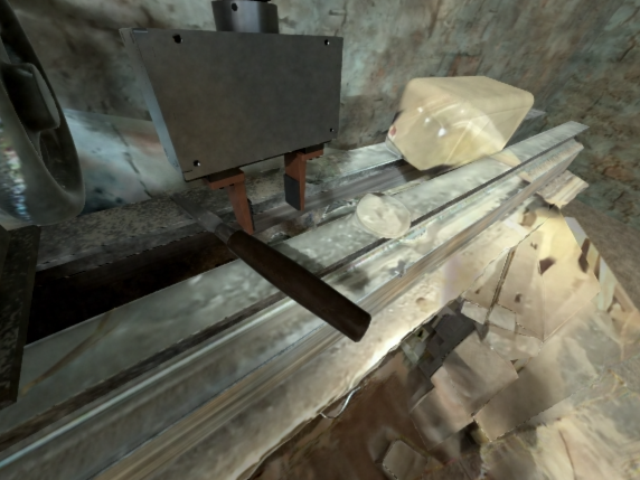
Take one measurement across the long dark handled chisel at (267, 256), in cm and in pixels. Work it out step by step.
Physical span: about 3.0 cm
Opposite edges: (256, 272), (274, 248)
Span in the image = sqrt((274 - 256)^2 + (272 - 248)^2) = 30 px
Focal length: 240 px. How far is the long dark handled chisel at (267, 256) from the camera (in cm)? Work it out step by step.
Depth = focal length * physical span / span in the image = 240 * 3.0 / 30 = 24.0 cm
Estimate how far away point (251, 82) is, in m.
0.162
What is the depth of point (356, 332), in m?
0.203
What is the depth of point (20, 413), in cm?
16.2
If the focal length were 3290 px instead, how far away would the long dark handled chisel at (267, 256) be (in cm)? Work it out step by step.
Depth = focal length * physical span / span in the image = 3290 * 3.0 / 30 = 329.0 cm
